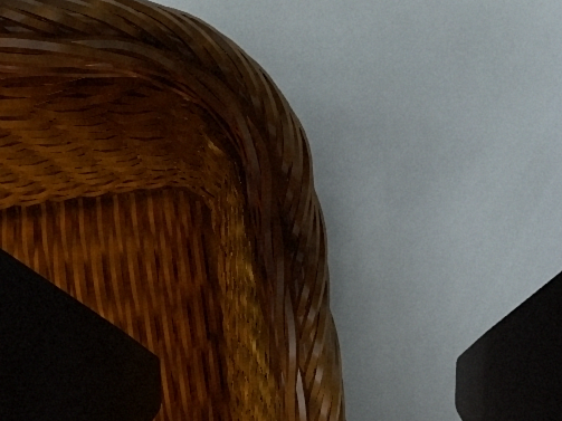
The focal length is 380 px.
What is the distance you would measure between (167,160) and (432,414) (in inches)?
7.31

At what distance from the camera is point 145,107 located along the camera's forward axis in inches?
3.58

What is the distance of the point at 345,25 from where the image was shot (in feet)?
0.56

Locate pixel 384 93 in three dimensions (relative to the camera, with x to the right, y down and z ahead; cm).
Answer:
(5.1, -5.8, 17.8)

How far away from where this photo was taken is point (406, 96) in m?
0.18

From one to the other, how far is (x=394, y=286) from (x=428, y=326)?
3.1 centimetres

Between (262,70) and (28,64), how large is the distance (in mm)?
38

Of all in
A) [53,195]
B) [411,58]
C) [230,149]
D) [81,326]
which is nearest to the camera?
[81,326]

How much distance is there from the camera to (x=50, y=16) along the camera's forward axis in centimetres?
6.2

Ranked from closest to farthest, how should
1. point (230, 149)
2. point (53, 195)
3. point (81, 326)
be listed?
point (81, 326) < point (230, 149) < point (53, 195)

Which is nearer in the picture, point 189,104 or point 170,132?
point 189,104

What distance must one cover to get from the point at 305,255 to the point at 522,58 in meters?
0.20

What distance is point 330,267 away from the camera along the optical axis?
0.18 m

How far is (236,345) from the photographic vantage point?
15.0 centimetres

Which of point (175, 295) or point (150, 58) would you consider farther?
point (175, 295)

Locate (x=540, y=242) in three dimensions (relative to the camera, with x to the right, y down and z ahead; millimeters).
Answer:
(152, 19, 206)

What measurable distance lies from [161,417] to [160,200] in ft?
0.27

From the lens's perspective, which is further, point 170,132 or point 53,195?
point 53,195

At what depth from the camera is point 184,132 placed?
103 mm

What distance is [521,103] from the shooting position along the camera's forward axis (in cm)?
19.6

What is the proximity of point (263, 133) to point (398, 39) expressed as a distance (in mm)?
141

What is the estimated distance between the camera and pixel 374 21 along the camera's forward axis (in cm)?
17.4

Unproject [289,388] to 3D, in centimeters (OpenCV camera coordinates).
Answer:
(0.2, 3.4, 7.5)
